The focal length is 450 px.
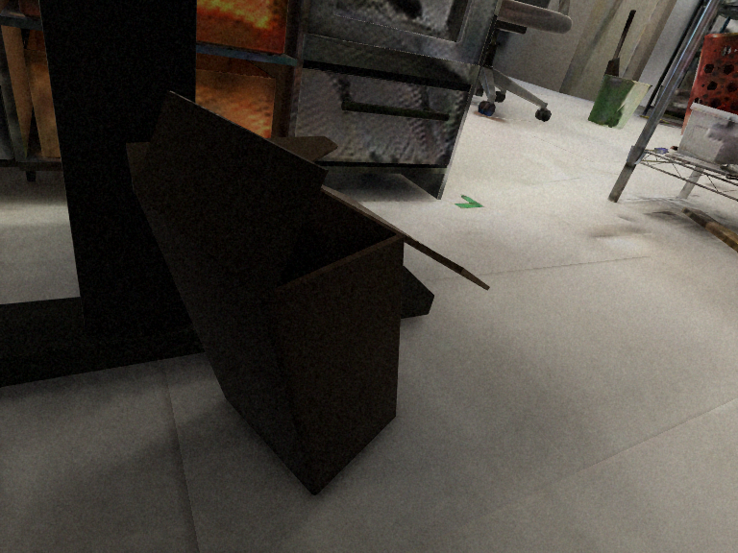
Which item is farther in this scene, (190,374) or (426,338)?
(426,338)

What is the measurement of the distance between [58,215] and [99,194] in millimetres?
349

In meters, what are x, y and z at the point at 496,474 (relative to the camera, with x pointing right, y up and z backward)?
(0.104, -0.162, -0.365)

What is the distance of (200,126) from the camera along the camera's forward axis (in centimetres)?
19.7

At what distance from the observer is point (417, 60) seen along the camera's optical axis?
72.0cm

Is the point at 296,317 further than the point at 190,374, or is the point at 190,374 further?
the point at 190,374

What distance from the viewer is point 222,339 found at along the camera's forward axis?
267 mm

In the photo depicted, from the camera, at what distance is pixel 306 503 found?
1.021ft

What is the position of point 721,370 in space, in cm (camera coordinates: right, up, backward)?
(45.4, -12.1, -57.6)

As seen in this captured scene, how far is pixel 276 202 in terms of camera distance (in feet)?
0.57

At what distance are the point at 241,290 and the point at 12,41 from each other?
1.977 feet

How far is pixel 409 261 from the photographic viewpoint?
0.66m

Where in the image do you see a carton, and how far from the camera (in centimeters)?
(328,360), 24.4 centimeters

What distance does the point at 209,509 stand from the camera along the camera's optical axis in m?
0.29

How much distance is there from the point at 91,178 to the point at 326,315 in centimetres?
18.6

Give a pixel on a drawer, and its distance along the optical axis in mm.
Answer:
[431, 126], 805 mm

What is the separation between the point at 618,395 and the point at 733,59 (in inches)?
42.25

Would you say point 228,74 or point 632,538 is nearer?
point 632,538

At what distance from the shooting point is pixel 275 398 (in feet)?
0.81
